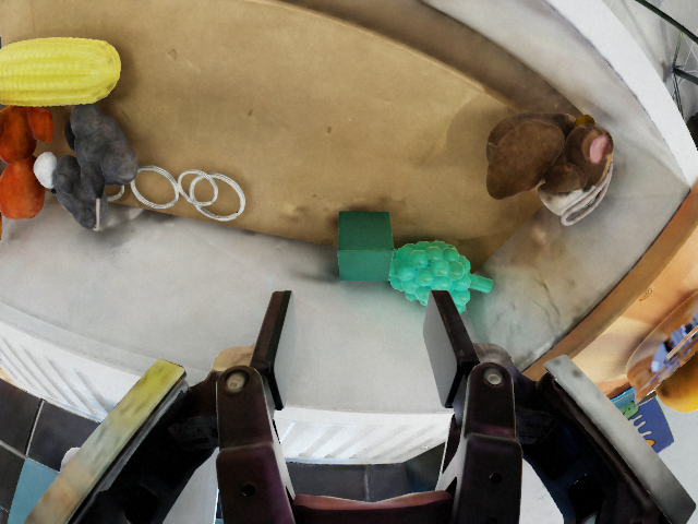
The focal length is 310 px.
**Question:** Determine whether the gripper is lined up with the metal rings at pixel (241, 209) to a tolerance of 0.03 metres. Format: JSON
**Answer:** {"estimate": false}

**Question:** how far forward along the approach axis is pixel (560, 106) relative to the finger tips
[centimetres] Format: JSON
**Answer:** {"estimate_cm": 5.6}

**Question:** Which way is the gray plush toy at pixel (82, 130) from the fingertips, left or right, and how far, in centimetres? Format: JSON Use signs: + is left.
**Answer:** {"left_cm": 12.5}

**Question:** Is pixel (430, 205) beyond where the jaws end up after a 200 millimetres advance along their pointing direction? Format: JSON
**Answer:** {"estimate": false}

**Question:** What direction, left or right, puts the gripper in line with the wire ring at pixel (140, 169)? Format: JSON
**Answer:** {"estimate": "left"}

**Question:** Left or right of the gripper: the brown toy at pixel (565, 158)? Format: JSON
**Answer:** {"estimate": "right"}

